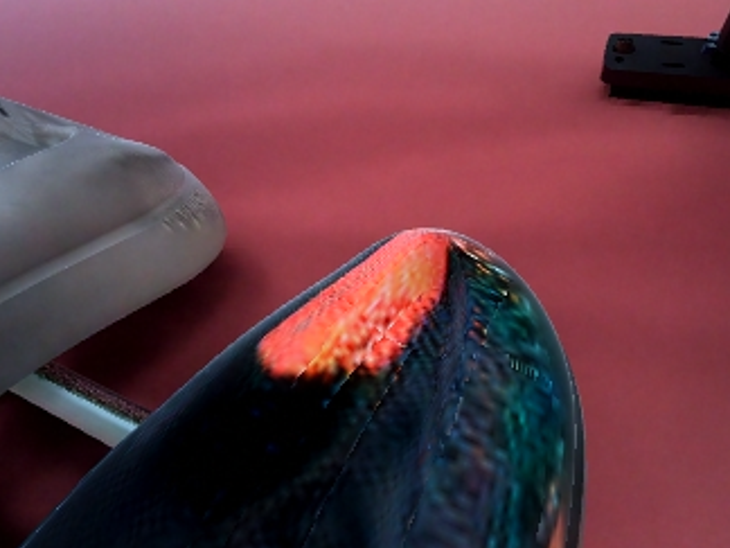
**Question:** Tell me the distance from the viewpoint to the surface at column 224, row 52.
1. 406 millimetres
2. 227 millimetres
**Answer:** 1.

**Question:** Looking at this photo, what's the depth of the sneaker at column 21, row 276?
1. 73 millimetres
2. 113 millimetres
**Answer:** 2.

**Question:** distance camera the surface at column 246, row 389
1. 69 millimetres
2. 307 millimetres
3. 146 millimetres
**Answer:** 1.

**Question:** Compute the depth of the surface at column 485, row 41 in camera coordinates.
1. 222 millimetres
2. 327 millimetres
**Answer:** 2.

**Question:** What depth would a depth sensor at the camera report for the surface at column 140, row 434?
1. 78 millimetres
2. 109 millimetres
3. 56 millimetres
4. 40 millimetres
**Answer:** 1.

